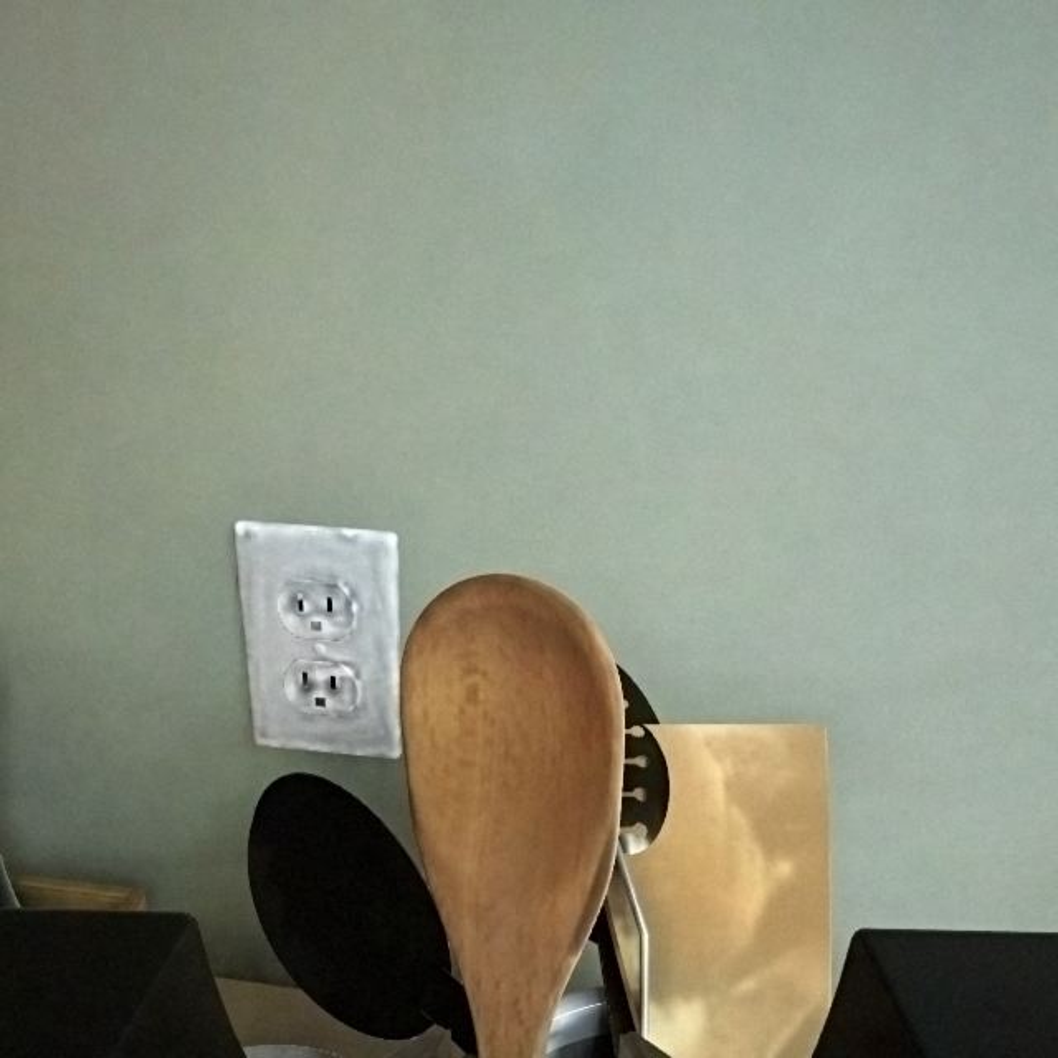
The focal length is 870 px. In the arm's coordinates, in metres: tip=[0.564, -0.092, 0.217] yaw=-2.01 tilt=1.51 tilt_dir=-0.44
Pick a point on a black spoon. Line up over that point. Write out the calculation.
Black spoon: pixel (376, 953)
Going straight down, the gripper lands: below the image
Gap right in the image ≈ -0.048 m
Gap up in the image ≈ 0.103 m
Image right, in the arm's axes = (cos(yaw), sin(yaw)) = (cos(-2.01), sin(-2.01)) = (-0.425, -0.905)
Image up, in the arm's axes = (-sin(yaw), cos(yaw)) = (0.905, -0.425)
Move = gap right × image right + gap up × image up = -0.048 × (-0.425, -0.905) + 0.103 × (0.905, -0.425) = (0.114, 0.000) m
Target = tip + move = (0.564, -0.092) + (0.114, 0.000) = (0.678, -0.092) m
Distance to move = √(0.114² + 0.000²) = 0.114 m
Lined up already (within 0.02 m)? 0.114 ≥ 0.02, so no
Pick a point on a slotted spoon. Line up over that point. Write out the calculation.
Slotted spoon: pixel (642, 708)
Going straight down, the gripper lands: below the image
Gap right in the image ≈ 0.034 m
Gap up in the image ≈ 0.146 m
Image right, in the arm's axes = (cos(yaw), sin(yaw)) = (cos(-2.01), sin(-2.01)) = (-0.425, -0.905)
Image up, in the arm's axes = (-sin(yaw), cos(yaw)) = (0.905, -0.425)
Move = gap right × image right + gap up × image up = 0.034 × (-0.425, -0.905) + 0.146 × (0.905, -0.425) = (0.118, -0.093) m
Target = tip + move = (0.564, -0.092) + (0.118, -0.093) = (0.682, -0.185) m
Distance to move = √(0.118² + (-0.093)²) = 0.150 m
Lined up already (within 0.02 m)? 0.150 ≥ 0.02, so no
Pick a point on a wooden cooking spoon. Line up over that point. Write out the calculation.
Wooden cooking spoon: pixel (491, 665)
Going straight down, the gripper lands: below the image
Gap right in the image ≈ -0.014 m
Gap up in the image ≈ 0.094 m
Image right, in the arm's axes = (cos(yaw), sin(yaw)) = (cos(-2.01), sin(-2.01)) = (-0.425, -0.905)
Image up, in the arm's axes = (-sin(yaw), cos(yaw)) = (0.905, -0.425)
Move = gap right × image right + gap up × image up = -0.014 × (-0.425, -0.905) + 0.094 × (0.905, -0.425) = (0.091, -0.027) m
Target = tip + move = (0.564, -0.092) + (0.091, -0.027) = (0.655, -0.119) m
Distance to move = √(0.091² + (-0.027)²) = 0.095 m
Lined up already (within 0.02 m)? 0.095 ≥ 0.02, so no
